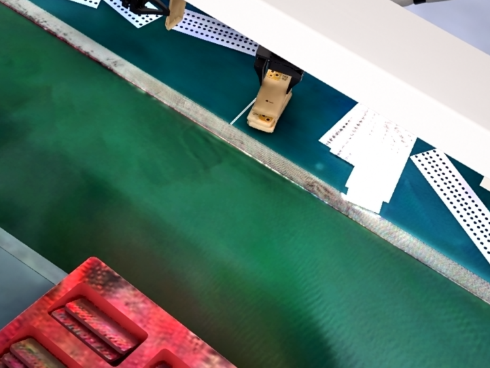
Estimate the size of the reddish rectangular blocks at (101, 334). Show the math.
Actual span ~ 12.3 cm
Edge pixels: (65, 305), (125, 353)
Apparent span = sqrt((125 - 65)**2 + (353 - 305)**2) = 77 px
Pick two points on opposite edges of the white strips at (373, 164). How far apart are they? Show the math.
Actual span ~ 6.4 cm
Edge pixels: (361, 160), (391, 170)
Apparent span = sqrt((391 - 361)**2 + (170 - 160)**2) = 32 px
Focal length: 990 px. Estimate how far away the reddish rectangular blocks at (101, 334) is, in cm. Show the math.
Distance from the camera = focal length * actual span / apparent span = 990 * 12.3 / 77 = 158.1 cm
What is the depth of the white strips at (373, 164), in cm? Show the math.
Distance from the camera = focal length * actual span / apparent span = 990 * 6.4 / 32 = 198.0 cm
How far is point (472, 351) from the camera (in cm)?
178.4
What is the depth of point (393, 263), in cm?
188.1
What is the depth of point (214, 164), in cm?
195.3
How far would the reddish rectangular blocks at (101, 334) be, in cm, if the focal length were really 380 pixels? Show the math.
Distance from the camera = focal length * actual span / apparent span = 380 * 12.3 / 77 = 60.7 cm
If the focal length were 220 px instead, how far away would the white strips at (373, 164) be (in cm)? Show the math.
Distance from the camera = focal length * actual span / apparent span = 220 * 6.4 / 32 = 44.0 cm
